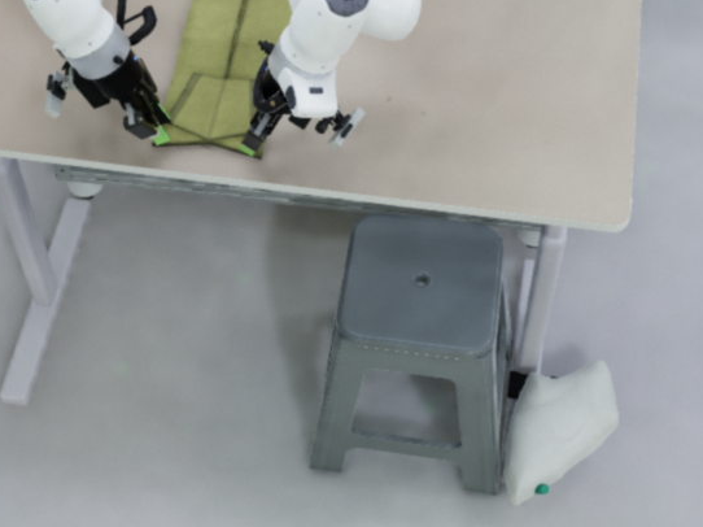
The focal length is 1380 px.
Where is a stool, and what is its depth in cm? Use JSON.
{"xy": [445, 309], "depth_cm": 242.8}
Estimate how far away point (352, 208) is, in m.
2.978
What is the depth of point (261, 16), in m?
2.244
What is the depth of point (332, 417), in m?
2.609
